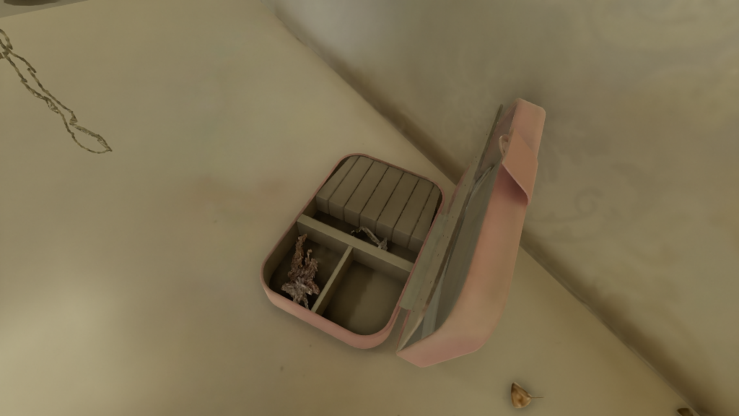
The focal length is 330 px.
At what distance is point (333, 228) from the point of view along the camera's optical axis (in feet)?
0.89

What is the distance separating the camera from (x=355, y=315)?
0.26 meters

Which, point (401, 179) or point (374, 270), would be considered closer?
point (374, 270)

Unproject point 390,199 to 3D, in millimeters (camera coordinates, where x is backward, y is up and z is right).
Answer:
(-293, 7, 18)

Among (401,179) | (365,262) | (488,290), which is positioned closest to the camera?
(488,290)

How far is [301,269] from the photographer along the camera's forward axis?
24.9 cm

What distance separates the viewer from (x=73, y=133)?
0.23 m

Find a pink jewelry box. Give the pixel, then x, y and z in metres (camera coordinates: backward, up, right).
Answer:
(436, 279), at (-0.136, -0.030, 0.028)

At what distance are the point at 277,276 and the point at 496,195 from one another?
19.1cm

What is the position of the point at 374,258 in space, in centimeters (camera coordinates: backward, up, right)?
(-26.1, -4.1, 0.4)

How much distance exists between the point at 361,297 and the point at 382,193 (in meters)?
0.09

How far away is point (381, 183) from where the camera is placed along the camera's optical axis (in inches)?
11.93

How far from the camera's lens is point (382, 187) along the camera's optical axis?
0.30 m

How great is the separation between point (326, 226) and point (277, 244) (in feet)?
0.14

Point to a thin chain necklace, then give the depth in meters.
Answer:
(46, 98), 0.208 meters

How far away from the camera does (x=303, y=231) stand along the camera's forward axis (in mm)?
284

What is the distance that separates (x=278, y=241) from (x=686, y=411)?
0.32m

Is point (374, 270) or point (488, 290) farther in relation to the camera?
point (374, 270)

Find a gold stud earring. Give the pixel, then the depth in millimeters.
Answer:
(517,399), 226 millimeters

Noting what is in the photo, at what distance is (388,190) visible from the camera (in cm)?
29.8
